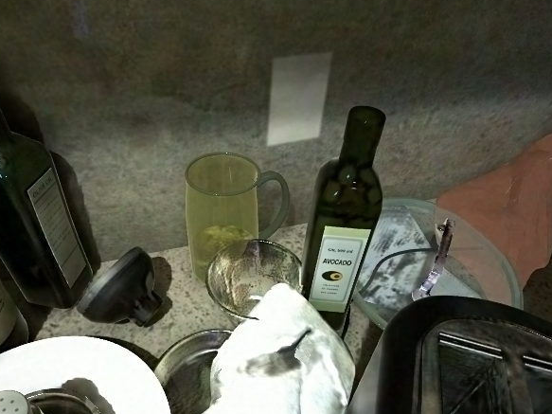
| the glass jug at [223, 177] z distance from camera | 49.3 cm |
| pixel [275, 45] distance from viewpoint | 41.6 cm |
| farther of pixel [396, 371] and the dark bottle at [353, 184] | The dark bottle at [353, 184] |
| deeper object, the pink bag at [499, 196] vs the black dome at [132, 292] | The pink bag |
